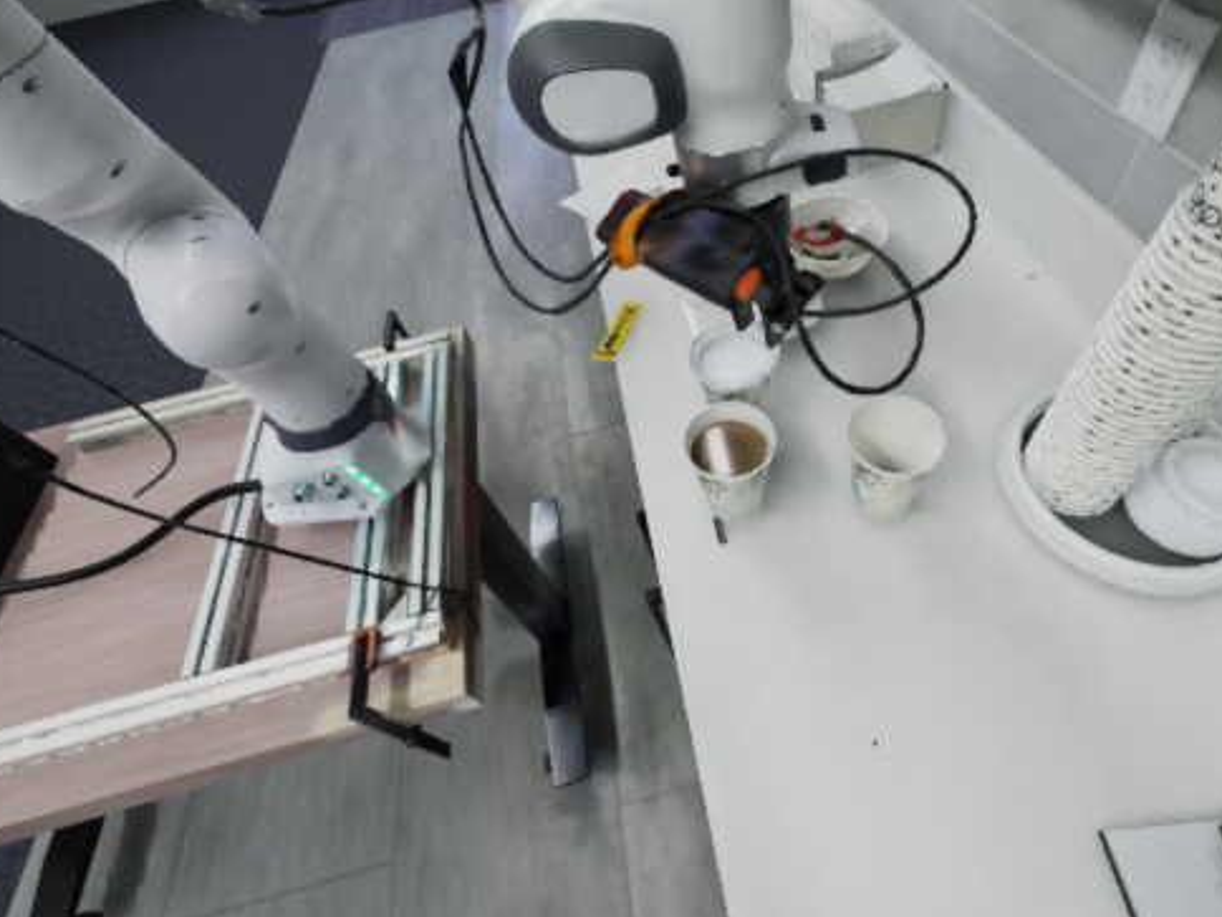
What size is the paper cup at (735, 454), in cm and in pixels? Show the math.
True span ≈ 11.8 cm
Opposite edges: (709, 405), (762, 505)
Apparent span = sqrt((762 - 709)^2 + (505 - 405)^2) = 113 px
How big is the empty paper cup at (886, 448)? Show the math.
True span ≈ 11.4 cm
Opposite edges: (853, 496), (919, 402)
Apparent span = sqrt((919 - 853)^2 + (496 - 402)^2) = 115 px
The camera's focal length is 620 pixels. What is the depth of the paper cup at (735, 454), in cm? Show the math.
Depth = focal length * true span / apparent span = 620 * 11.8 / 113 = 64.7 cm
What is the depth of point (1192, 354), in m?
0.426
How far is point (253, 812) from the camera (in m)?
1.304
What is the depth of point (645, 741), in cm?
129.5
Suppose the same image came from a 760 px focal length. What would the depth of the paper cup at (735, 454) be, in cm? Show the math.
Depth = focal length * true span / apparent span = 760 * 11.8 / 113 = 79.4 cm
